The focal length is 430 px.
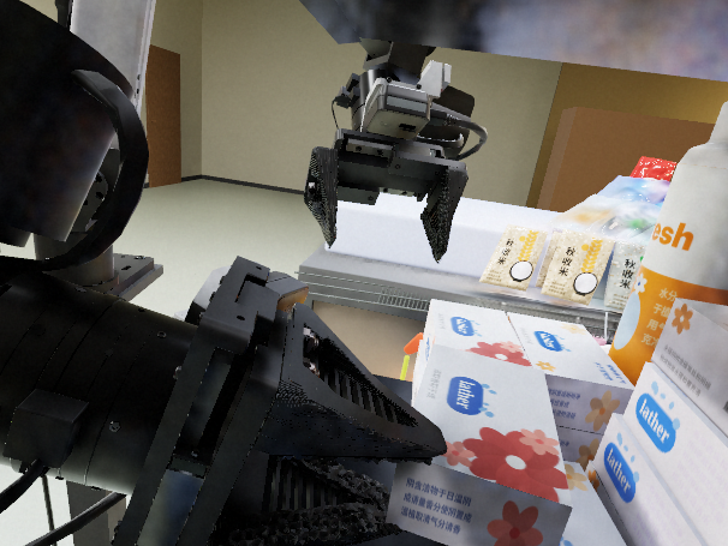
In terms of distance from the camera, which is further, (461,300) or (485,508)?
(461,300)

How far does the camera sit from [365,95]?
42.4 cm

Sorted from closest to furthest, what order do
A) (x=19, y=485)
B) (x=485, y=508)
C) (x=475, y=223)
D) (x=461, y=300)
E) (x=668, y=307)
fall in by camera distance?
(x=19, y=485)
(x=485, y=508)
(x=668, y=307)
(x=461, y=300)
(x=475, y=223)

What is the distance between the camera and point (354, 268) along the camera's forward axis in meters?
1.712

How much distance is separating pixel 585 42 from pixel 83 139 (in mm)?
233

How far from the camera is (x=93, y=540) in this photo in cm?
50.1

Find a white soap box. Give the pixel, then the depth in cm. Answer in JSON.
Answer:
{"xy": [652, 411], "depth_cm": 20.0}

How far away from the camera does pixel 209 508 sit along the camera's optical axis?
122 millimetres

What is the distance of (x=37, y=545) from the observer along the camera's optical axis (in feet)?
0.584

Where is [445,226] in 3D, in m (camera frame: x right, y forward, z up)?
(0.070, 0.368, 0.040)

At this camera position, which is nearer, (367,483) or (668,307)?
(367,483)

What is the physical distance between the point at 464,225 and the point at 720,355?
1.589m

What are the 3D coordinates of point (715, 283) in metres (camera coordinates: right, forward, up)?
(0.211, 0.257, -0.006)

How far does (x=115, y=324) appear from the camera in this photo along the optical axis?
129 mm

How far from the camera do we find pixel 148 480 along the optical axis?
11.8 centimetres

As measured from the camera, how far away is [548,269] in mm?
1581

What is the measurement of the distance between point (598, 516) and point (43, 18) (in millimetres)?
288

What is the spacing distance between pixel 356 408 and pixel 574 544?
0.437 ft
